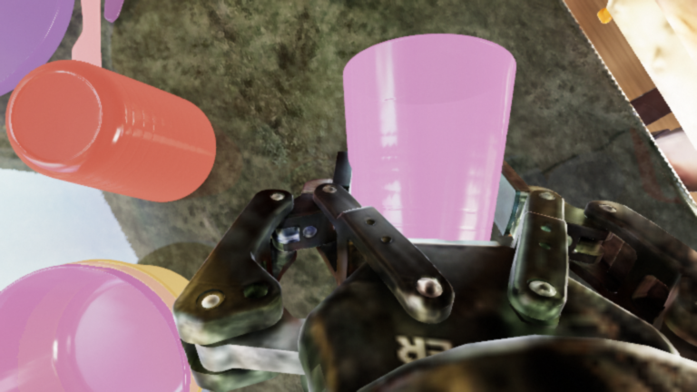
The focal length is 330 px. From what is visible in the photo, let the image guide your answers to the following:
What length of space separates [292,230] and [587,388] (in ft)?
0.322

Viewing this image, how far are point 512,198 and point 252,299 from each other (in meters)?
0.106

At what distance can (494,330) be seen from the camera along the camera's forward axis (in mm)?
73

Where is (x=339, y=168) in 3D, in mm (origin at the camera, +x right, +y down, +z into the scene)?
(-4, -12, 144)

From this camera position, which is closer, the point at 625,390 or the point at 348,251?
the point at 625,390

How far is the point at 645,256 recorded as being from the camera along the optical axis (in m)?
0.098

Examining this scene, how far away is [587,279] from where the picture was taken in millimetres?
120

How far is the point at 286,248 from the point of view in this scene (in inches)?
4.83

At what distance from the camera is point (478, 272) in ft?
0.293

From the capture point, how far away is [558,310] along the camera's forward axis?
0.073 meters

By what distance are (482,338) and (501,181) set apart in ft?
0.289

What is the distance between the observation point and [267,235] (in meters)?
0.101

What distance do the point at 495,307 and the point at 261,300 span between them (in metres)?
0.055

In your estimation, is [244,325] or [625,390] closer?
[625,390]

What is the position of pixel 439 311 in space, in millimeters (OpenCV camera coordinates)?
(19, 25, 71)

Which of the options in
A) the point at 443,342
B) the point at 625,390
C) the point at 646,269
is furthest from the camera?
the point at 646,269

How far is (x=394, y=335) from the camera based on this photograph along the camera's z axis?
72mm
